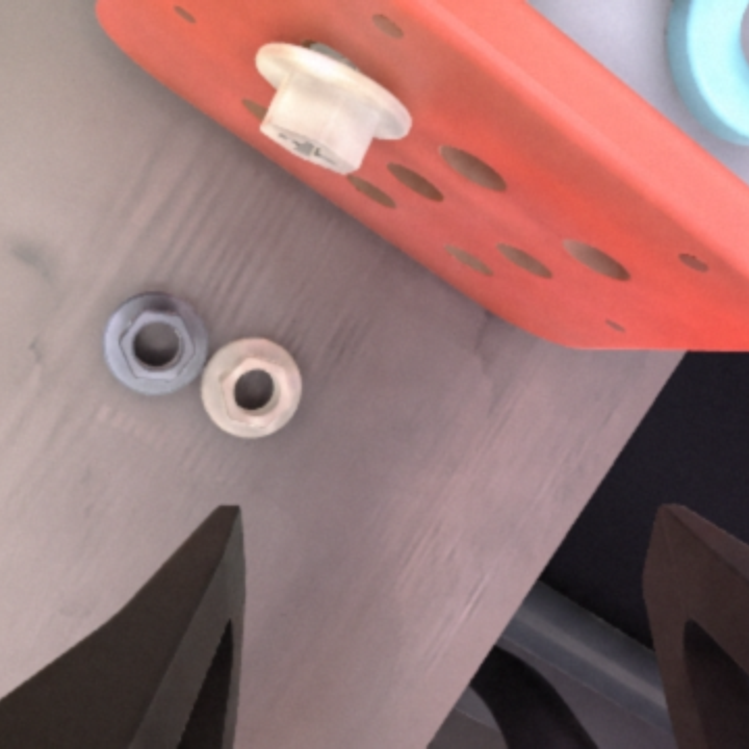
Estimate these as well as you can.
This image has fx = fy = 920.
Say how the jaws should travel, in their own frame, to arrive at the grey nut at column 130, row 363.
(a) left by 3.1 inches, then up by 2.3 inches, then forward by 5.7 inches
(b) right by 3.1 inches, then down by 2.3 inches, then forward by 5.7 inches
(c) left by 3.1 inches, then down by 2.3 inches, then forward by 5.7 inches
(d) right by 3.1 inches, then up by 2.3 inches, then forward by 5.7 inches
c

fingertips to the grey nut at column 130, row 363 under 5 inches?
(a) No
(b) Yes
a

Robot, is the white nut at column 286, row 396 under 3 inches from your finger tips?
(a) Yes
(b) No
b

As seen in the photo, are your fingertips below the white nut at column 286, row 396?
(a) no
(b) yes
b

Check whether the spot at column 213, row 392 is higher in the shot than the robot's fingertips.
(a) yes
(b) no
a

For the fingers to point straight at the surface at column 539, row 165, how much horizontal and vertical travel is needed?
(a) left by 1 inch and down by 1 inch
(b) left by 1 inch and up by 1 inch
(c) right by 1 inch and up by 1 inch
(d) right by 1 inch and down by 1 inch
c

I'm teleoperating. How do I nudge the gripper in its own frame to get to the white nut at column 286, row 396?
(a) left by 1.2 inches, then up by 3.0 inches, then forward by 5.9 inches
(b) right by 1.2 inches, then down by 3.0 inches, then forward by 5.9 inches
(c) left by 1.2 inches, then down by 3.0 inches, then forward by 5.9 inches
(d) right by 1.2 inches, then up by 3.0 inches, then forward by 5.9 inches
c

